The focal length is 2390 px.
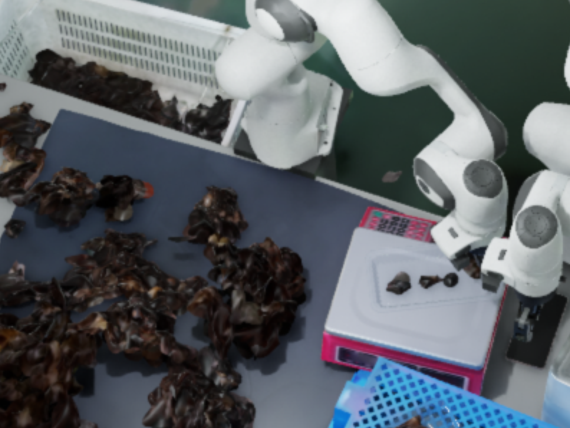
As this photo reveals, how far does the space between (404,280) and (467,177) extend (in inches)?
15.45

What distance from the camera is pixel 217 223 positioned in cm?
455.2

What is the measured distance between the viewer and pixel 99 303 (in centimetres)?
452.6

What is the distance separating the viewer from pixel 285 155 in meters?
4.595

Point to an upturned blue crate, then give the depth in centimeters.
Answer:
(402, 379), 431.0 centimeters

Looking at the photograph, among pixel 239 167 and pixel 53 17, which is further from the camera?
pixel 53 17

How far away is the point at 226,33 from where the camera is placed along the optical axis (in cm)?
507.2

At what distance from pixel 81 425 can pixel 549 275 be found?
94.6 centimetres

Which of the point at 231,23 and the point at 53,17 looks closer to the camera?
the point at 53,17

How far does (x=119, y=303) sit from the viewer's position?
14.546ft

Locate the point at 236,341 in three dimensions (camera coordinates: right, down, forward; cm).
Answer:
(-9.0, 23.4, 440.6)

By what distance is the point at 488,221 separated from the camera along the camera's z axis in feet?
13.448

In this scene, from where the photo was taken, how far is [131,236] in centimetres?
457.7

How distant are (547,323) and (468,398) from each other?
0.310m

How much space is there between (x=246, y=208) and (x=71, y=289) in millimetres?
371

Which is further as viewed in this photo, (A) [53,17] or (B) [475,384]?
(A) [53,17]

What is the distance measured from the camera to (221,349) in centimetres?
436.7

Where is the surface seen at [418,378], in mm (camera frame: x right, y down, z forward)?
(236, 291, 4235)
